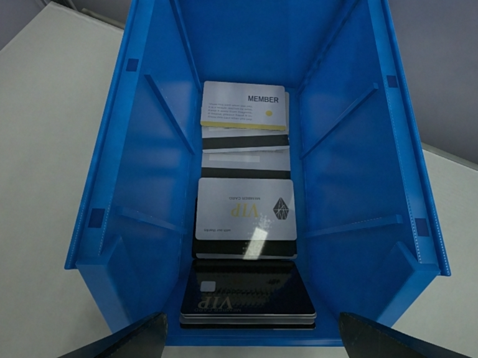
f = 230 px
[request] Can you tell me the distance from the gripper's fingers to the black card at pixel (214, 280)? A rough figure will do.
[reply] Around 6 centimeters
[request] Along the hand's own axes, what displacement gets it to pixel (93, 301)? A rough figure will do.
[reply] Left by 12 centimeters, then down by 6 centimeters, then forward by 5 centimeters
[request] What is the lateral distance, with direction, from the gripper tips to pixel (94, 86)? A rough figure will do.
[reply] Left by 16 centimeters
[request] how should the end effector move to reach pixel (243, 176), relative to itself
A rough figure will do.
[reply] Left by 0 centimeters, then up by 2 centimeters, then forward by 12 centimeters
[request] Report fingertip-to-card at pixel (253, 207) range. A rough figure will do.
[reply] Around 10 centimeters
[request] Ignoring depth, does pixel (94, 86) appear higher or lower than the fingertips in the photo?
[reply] Higher
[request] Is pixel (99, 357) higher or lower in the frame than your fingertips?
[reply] Lower
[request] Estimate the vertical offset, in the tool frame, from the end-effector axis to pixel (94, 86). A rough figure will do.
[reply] Up by 9 centimeters
